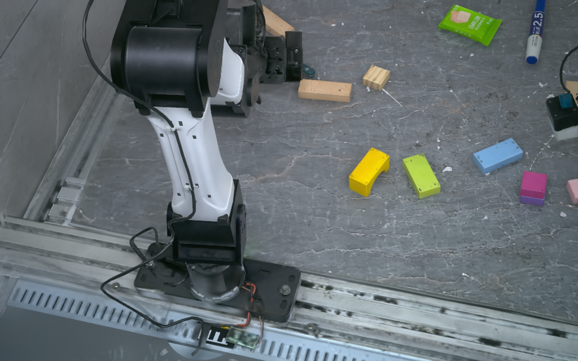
width of the lime green wood block near (424, 185) (meters)? Use a full sentence.
Answer:
The span of the lime green wood block near (424, 185) from edge to edge is 0.03 m.
Check whether the width of the magenta wood cube near (534, 189) is under 0.07 m. Write 1 for yes and 0 for no.
Answer:
1
Tell me how wide the yellow wood block near (357, 179) is. (Unit: meters) Use a full sentence.
Answer:
A gripper closing on the yellow wood block near (357, 179) needs an opening of about 0.03 m.
Let's figure out how wide the natural wood block near (374, 73) is. (Unit: meters) Use a full sentence.
Answer:
The estimated width of the natural wood block near (374, 73) is 0.03 m.
How much length does the yellow wood block near (357, 179) have (meters)? Use a full sentence.
Answer:
The longest side of the yellow wood block near (357, 179) is approximately 0.07 m.
So how long's the blue wood block near (487, 162) (meters)? Use a full sentence.
Answer:
From one end to the other, the blue wood block near (487, 162) is roughly 0.06 m.
Tell me the width of the blue wood block near (487, 162) in the real world. (Unit: meters) Use a full sentence.
Answer:
The blue wood block near (487, 162) has a width of 0.03 m.
How much does the lime green wood block near (424, 185) measure along its longest side (meters)? Use a full sentence.
Answer:
End to end, the lime green wood block near (424, 185) spans about 0.06 m.
